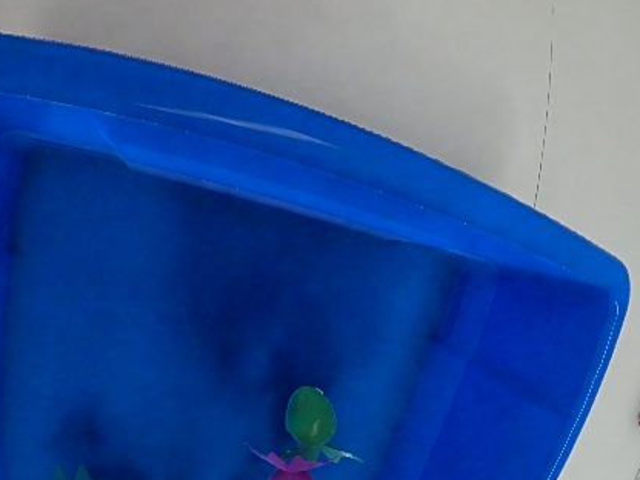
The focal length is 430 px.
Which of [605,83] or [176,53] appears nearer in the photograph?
[176,53]

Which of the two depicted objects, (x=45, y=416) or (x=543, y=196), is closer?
(x=45, y=416)

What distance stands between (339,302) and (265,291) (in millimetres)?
30

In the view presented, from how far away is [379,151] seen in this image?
2.77 inches

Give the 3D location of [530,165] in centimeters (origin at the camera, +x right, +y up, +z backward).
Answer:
(10.5, 3.9, -19.5)

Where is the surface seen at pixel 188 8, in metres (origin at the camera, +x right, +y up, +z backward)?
(-0.046, 0.085, -0.135)

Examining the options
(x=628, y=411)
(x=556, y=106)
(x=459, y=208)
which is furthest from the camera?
(x=628, y=411)

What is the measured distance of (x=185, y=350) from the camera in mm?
144

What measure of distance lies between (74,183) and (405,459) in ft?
0.558

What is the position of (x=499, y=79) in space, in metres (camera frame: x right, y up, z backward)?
(0.086, 0.078, -0.183)

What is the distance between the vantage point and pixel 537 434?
114 mm

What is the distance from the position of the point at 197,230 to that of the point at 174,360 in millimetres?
48

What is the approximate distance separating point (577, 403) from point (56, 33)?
0.211 m

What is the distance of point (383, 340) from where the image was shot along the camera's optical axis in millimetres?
172

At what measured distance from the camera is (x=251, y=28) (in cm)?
14.3

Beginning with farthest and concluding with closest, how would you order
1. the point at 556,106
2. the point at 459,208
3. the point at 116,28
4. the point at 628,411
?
the point at 628,411
the point at 556,106
the point at 116,28
the point at 459,208

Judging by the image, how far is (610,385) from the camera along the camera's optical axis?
0.834 feet

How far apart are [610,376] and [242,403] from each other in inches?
10.45

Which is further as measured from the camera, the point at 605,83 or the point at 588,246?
the point at 605,83

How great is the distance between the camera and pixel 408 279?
172 millimetres

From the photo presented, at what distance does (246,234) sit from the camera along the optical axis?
0.147 m

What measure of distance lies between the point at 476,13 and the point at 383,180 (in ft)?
0.514

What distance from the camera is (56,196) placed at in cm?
12.3
